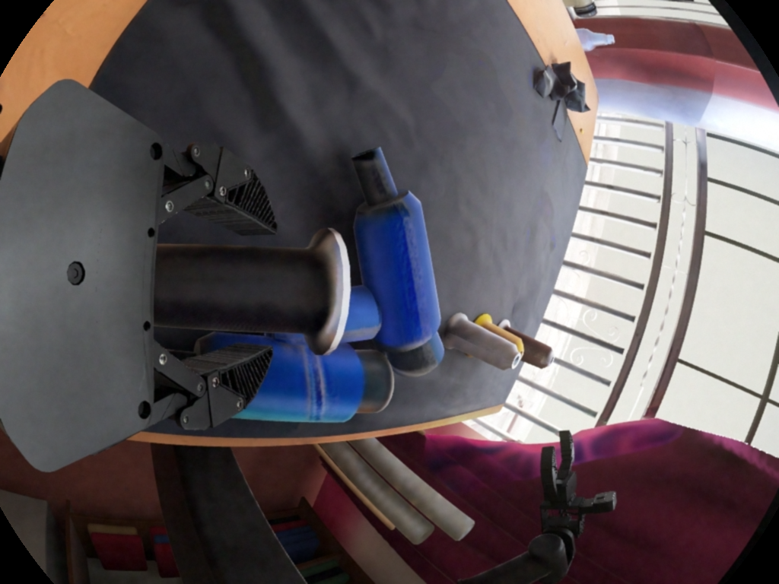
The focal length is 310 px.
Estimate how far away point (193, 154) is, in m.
0.092
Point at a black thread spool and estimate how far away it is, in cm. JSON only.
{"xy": [222, 299], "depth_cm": 13.9}
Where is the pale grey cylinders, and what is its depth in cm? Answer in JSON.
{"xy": [413, 487], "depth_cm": 89.9}
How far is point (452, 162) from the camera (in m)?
0.360
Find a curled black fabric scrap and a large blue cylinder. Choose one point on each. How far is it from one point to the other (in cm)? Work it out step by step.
Curled black fabric scrap: pixel (553, 84), depth ≈ 47.2 cm
Large blue cylinder: pixel (405, 299), depth ≈ 28.4 cm
Offset in the image plane ≈ 54.7 cm
Depth offset = 47.2 − 28.4 = 18.8 cm
Straight-line distance = √(offset in the image plane² + depth offset²) = √(54.7² + 18.8²) = 57.8 cm
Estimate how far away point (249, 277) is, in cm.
14.6
